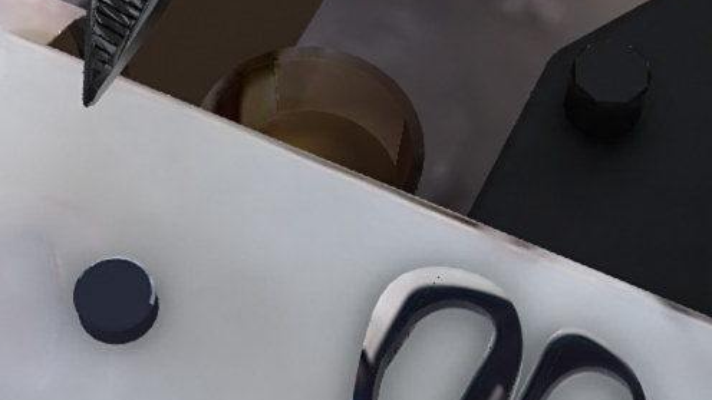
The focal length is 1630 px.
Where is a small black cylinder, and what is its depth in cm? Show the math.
Location: (99, 294)
Endpoints: (102, 259), (130, 342)
Size in pixels = sqrt((130 - 102)^2 + (342 - 259)^2) = 88 px
Physical size ≈ 2.7 cm
Depth = focal length * physical size / size in pixels = 1630 * 2.7 / 88 = 50.0 cm
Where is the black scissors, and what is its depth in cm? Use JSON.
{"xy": [576, 354], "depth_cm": 49.3}
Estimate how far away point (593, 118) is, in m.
1.10
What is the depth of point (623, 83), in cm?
108.7
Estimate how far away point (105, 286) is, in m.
0.51
